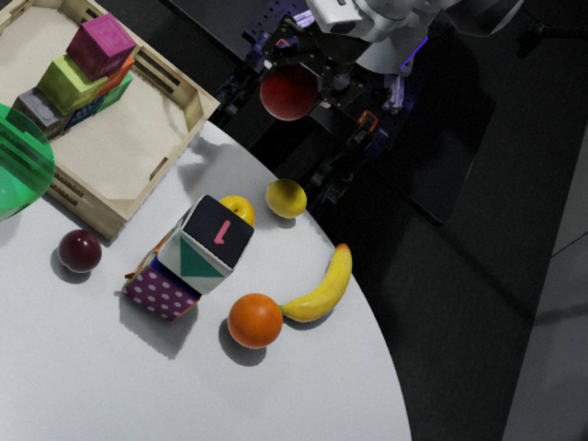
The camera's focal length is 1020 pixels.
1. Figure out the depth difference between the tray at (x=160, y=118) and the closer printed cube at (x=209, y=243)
28 centimetres
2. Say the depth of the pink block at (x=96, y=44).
125 centimetres
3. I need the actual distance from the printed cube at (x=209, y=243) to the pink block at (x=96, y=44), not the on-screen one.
29 centimetres
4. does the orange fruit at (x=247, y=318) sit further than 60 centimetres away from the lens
Yes
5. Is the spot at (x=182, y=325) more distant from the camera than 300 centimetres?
No
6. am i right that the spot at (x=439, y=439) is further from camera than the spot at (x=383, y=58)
Yes
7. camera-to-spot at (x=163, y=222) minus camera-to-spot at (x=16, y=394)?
24 centimetres
